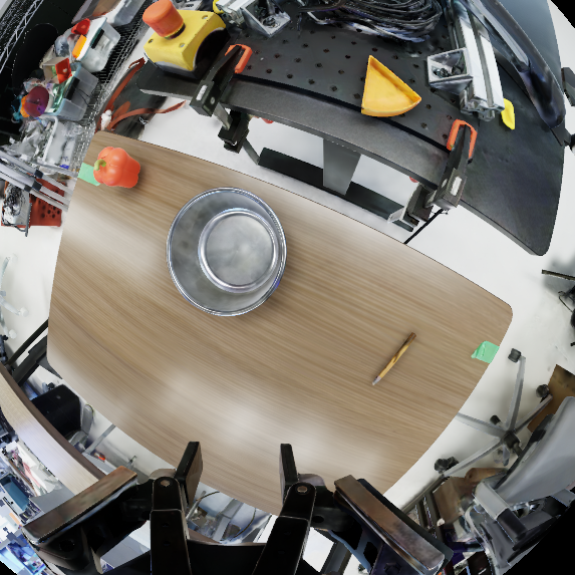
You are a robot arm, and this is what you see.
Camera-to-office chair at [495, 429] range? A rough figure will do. Close to 81 centimetres.
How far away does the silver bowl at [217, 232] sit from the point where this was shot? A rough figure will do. 28 centimetres, roughly.
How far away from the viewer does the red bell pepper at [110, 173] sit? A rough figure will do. 23 centimetres from the camera.
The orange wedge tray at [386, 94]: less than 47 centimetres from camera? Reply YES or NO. YES
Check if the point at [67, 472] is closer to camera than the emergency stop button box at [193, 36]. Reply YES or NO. NO
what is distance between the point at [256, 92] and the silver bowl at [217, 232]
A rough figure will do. The distance is about 17 centimetres.
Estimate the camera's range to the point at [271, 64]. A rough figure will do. It's roughly 23 centimetres from the lens.
